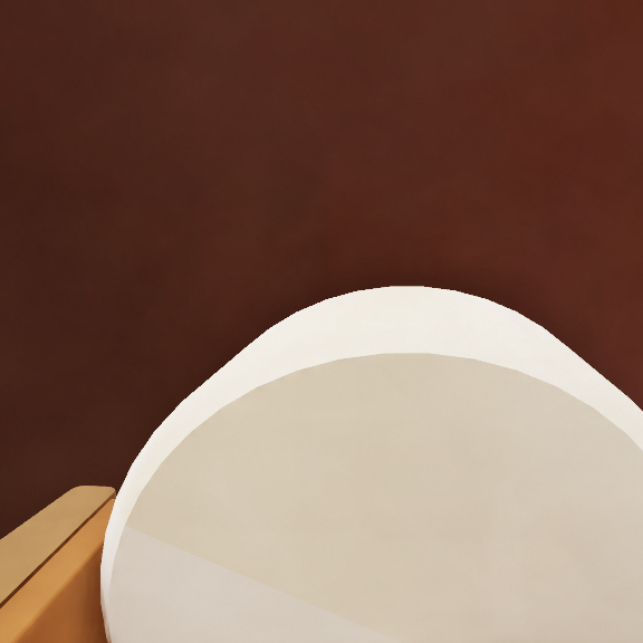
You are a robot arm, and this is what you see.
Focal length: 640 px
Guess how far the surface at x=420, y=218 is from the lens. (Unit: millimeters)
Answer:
101
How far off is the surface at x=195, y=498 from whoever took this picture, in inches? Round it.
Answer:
2
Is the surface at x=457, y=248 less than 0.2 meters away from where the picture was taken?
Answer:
Yep
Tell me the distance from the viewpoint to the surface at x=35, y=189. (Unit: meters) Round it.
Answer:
0.11
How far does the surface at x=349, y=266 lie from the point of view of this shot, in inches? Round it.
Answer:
4
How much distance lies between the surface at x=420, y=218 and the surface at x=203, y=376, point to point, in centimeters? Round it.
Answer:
4
